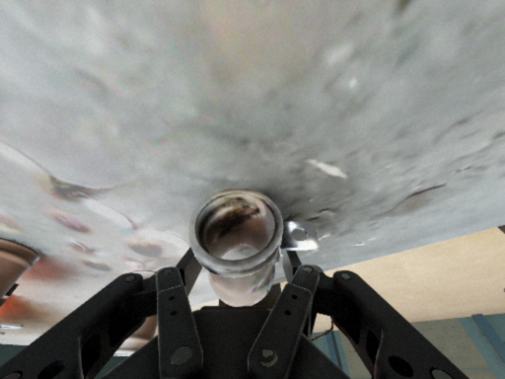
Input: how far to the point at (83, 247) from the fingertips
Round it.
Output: 17 centimetres
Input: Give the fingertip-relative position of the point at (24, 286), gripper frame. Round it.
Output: 33 centimetres left, 11 centimetres down and 10 centimetres forward
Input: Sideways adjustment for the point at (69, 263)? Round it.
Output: 21 centimetres left
